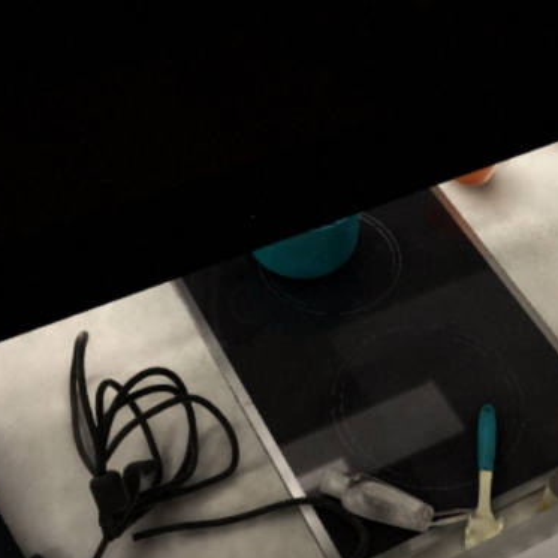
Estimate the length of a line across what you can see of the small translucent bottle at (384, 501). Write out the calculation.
Actual size ≈ 11.1 cm
Endpoints: (321, 481), (448, 523)
Size in pixels = √((448 − 321)² + (523 − 481)²) = 134 px
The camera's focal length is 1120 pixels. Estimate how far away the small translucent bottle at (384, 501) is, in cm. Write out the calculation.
Distance from the camera = focal length × actual size ÷ size in pixels = 1120 × 11.1 ÷ 134 = 92.8 cm
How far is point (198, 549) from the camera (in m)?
0.913
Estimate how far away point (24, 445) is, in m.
0.958
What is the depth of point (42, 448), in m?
0.958
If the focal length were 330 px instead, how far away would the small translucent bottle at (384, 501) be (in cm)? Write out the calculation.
Distance from the camera = focal length × actual size ÷ size in pixels = 330 × 11.1 ÷ 134 = 27.3 cm
